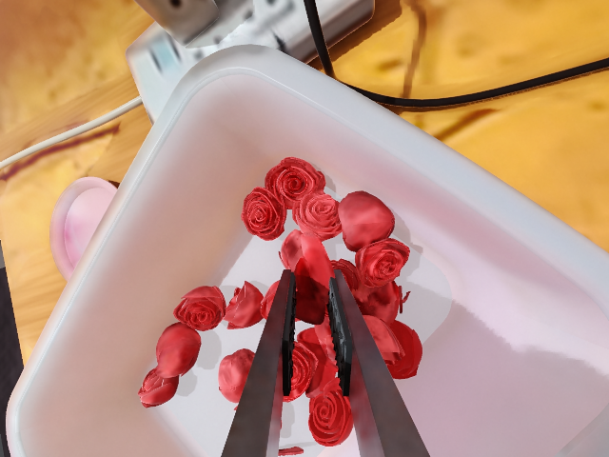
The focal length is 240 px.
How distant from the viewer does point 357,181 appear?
0.431ft

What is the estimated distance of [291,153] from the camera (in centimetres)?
14.6

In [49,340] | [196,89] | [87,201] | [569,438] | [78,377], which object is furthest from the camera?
[87,201]

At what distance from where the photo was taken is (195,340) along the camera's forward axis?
174 mm

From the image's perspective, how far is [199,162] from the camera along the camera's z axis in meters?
0.127

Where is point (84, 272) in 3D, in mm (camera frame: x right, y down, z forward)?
(-117, 23, 125)

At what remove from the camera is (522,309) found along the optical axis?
10.2cm

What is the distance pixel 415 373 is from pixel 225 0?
0.251 meters

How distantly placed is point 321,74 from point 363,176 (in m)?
0.050

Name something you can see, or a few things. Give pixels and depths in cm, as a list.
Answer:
- red rose (265, 225): 15.3 cm
- long red petal (316, 260): 11.9 cm

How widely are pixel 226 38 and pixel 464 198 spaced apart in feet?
0.552

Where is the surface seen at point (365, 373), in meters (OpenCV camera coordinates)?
(0.016, 0.037, 0.060)

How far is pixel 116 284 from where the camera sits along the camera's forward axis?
0.138 m

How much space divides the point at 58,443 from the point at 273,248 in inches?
7.57

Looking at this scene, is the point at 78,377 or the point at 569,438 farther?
the point at 78,377

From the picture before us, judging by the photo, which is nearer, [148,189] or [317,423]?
[148,189]

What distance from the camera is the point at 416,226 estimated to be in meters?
0.128

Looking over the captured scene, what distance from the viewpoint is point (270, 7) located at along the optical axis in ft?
0.468
